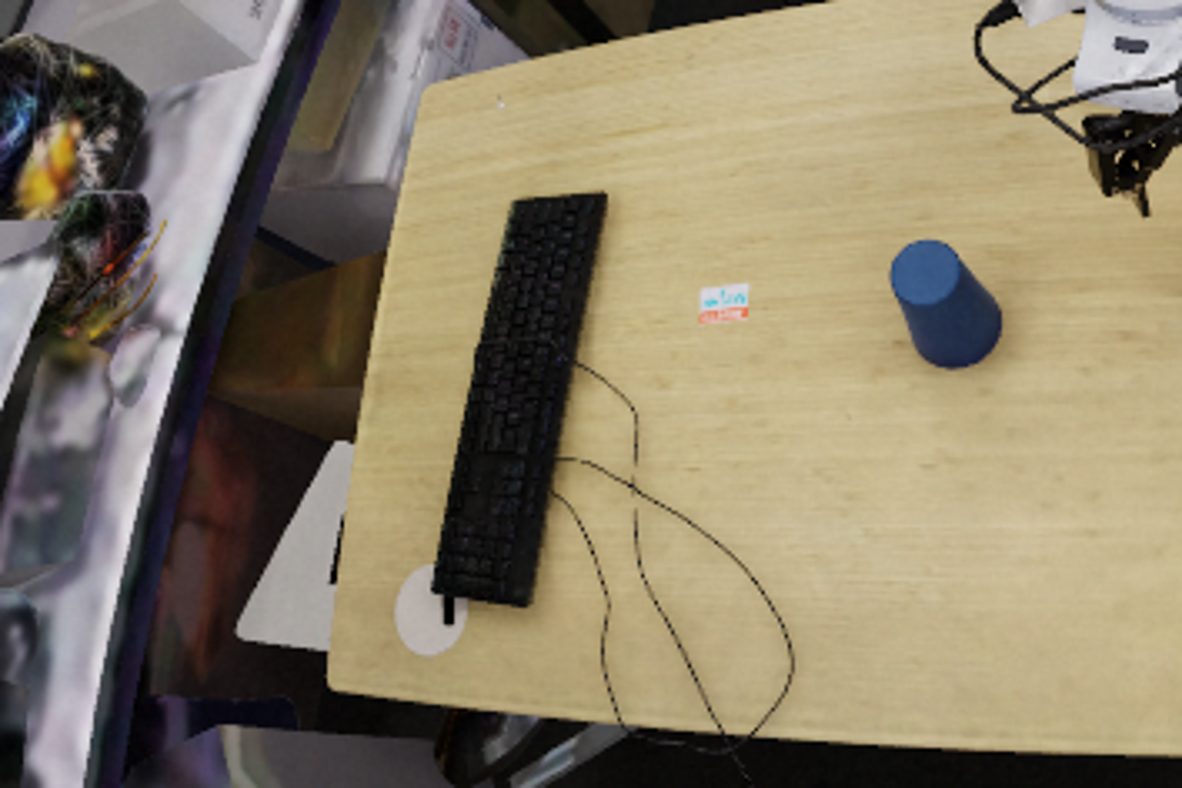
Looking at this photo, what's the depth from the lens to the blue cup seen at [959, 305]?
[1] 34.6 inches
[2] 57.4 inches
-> 1
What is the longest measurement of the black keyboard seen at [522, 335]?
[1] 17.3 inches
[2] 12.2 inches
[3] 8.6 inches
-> 1
